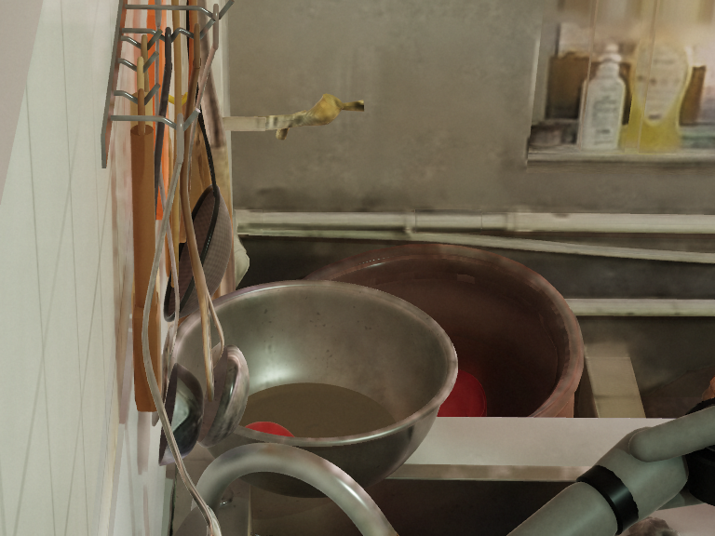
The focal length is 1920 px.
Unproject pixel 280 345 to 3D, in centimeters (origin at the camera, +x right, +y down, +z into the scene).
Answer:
(-8.5, 8.6, 212.8)

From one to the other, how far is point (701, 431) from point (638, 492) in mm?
80

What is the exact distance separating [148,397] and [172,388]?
0.186 meters

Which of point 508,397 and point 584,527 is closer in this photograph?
point 584,527

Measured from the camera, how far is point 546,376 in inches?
118.12

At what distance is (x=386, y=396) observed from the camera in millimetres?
2102

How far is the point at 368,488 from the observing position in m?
2.018

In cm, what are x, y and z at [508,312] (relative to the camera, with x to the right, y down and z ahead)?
(23.9, 7.0, 303.5)

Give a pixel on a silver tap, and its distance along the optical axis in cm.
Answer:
(287,462), 154.9 cm

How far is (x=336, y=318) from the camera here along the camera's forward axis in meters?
2.126

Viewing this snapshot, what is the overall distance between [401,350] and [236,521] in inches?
11.12

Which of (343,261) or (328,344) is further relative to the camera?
(343,261)

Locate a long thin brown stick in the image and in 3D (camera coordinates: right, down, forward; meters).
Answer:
(178, 53), at (-0.144, -0.173, 1.546)

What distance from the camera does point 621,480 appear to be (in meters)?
1.736

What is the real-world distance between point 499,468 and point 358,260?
104.1 centimetres

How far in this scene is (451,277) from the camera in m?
3.049

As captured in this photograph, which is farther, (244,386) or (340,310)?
(340,310)

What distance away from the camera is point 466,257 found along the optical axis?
303.6 centimetres

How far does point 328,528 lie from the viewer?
6.708 ft

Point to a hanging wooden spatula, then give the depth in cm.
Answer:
(198, 274), 150.5 cm
